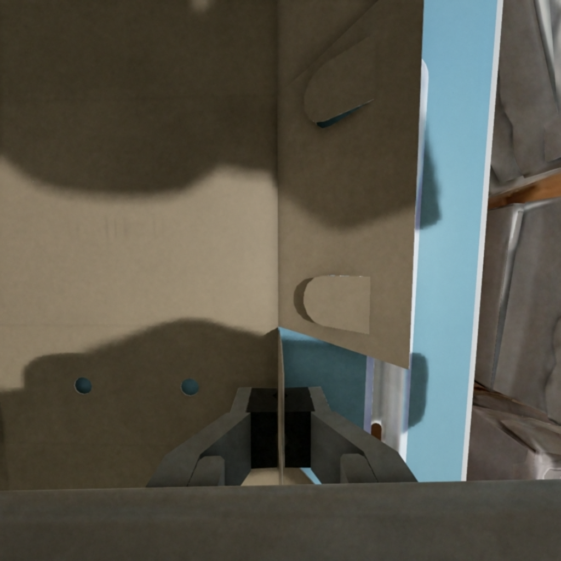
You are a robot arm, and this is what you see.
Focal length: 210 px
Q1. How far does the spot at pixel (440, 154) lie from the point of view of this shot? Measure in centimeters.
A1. Depth: 10.5 centimeters.

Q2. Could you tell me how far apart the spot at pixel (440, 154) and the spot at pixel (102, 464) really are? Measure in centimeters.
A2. Somewhere around 24.4 centimeters.

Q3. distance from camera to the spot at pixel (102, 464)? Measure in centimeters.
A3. It's about 12.0 centimeters away.

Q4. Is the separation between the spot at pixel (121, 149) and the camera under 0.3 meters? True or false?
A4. true

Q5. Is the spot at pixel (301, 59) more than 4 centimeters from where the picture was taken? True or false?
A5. true

